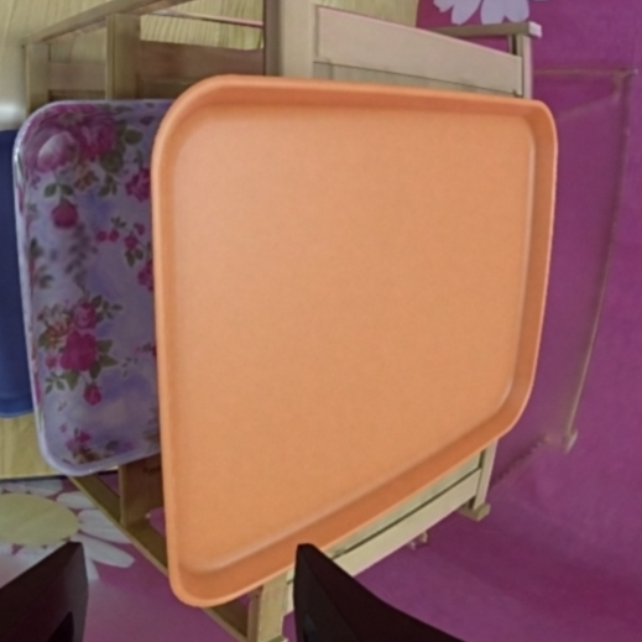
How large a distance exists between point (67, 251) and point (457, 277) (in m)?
0.22

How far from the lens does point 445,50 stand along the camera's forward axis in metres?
0.30

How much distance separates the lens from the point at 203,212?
211mm

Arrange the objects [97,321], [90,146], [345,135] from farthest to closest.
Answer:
[97,321] > [90,146] > [345,135]

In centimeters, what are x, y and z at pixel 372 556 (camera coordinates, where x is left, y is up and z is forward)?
(-3.7, -15.0, 37.0)

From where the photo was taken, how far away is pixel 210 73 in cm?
35.1

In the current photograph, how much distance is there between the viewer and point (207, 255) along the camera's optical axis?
0.22 metres

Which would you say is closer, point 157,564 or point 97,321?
point 97,321

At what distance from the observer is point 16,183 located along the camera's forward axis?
0.887 ft

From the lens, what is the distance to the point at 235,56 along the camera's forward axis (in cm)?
36.1

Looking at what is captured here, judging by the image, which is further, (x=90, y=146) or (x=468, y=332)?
(x=468, y=332)

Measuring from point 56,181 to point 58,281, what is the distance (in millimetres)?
56

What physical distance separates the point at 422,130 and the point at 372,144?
0.127ft

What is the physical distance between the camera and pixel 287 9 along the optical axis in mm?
215

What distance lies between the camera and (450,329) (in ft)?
1.15

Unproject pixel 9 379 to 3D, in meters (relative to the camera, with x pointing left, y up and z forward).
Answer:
(0.247, -0.053, 0.444)
